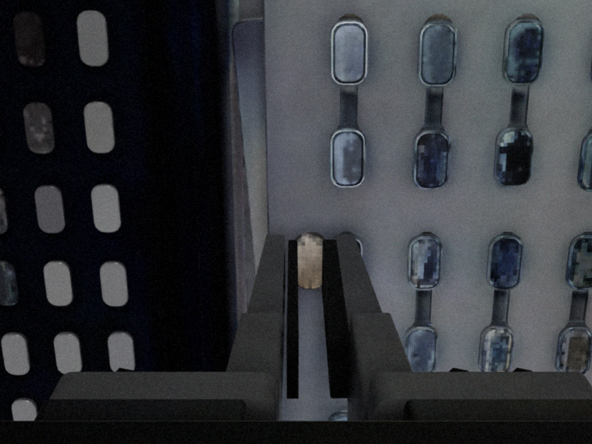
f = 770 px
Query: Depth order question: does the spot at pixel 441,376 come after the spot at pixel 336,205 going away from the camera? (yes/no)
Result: No
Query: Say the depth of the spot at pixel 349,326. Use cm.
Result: 13.1
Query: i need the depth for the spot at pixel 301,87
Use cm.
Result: 18.4
